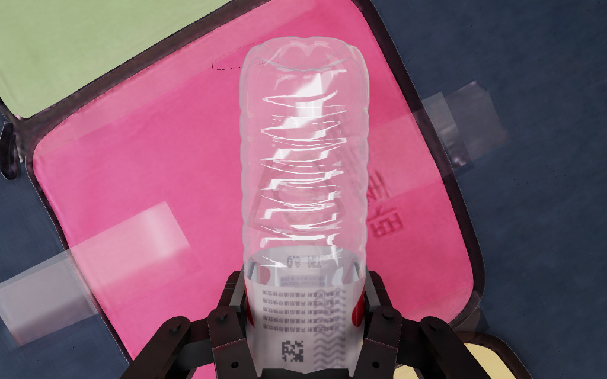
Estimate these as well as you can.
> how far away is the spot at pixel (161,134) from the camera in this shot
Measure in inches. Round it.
9 inches
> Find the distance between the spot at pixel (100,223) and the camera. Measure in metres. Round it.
0.24 metres
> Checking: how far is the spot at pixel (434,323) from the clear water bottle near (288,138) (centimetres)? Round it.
10 centimetres
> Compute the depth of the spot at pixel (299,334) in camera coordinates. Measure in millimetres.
131 millimetres
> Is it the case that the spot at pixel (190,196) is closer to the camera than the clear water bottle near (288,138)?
no
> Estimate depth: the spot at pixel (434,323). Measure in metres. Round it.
0.12 metres
